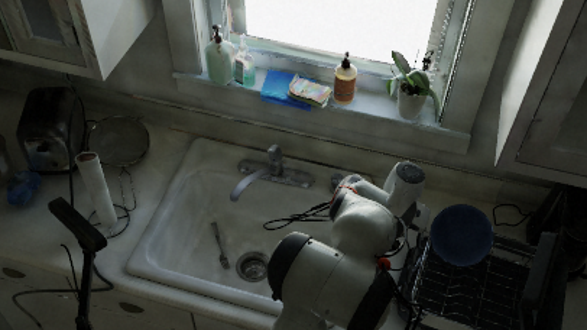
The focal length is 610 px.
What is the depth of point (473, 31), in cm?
152.6
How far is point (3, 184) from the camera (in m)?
1.949
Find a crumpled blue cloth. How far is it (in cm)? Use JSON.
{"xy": [18, 187], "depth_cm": 186.5}
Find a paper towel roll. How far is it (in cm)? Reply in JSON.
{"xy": [87, 161], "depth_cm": 164.4}
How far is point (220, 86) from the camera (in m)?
1.908
